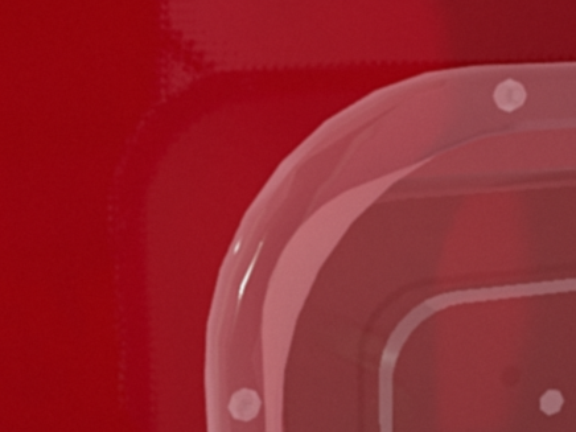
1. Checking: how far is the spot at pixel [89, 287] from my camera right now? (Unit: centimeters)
9.6 cm
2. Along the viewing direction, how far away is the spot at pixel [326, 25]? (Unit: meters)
0.099 m
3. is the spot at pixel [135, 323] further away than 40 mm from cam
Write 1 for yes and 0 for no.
1
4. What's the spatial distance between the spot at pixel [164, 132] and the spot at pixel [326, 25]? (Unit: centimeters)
2.2 cm
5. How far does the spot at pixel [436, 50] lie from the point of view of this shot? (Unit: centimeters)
10.3 cm
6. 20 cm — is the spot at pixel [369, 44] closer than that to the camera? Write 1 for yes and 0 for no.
1
